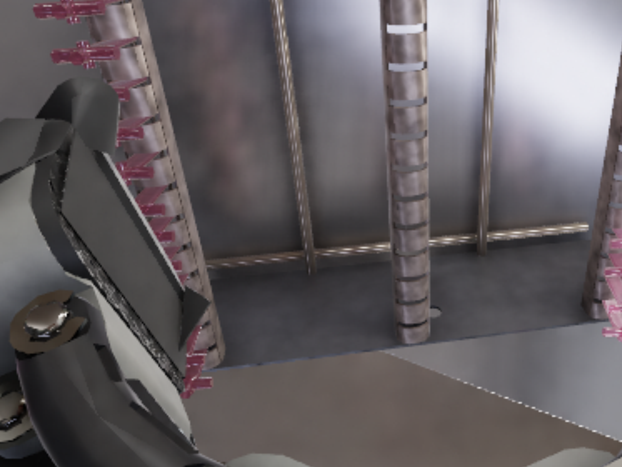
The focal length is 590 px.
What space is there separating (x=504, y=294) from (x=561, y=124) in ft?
0.280

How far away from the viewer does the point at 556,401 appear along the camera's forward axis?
36.7 centimetres

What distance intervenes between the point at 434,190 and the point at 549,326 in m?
0.083

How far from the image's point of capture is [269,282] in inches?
11.63

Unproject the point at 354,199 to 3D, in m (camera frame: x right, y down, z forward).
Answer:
(0.022, -0.017, 0.284)

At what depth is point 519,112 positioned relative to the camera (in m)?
0.257

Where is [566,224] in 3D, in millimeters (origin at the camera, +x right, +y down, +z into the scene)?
(133, -4, 289)

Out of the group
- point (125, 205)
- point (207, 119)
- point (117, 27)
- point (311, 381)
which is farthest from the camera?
point (311, 381)

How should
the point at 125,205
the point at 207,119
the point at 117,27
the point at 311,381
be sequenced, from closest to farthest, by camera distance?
1. the point at 125,205
2. the point at 117,27
3. the point at 207,119
4. the point at 311,381

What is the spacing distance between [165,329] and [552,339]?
0.277 m

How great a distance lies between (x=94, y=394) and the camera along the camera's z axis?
7.4cm

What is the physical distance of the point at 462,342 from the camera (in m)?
0.337

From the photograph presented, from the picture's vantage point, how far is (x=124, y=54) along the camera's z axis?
18.3 centimetres

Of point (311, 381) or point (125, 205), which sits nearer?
point (125, 205)

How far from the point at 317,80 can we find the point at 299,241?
0.272 feet

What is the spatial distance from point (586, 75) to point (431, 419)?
17.07 inches

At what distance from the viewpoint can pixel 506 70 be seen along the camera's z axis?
0.246m

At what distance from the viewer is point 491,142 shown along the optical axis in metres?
0.255

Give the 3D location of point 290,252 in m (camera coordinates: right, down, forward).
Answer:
(-0.008, 0.009, 0.298)

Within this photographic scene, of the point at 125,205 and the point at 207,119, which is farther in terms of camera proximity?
the point at 207,119

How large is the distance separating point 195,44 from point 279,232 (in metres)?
0.096

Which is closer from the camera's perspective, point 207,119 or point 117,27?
point 117,27

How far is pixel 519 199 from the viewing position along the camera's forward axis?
0.283m
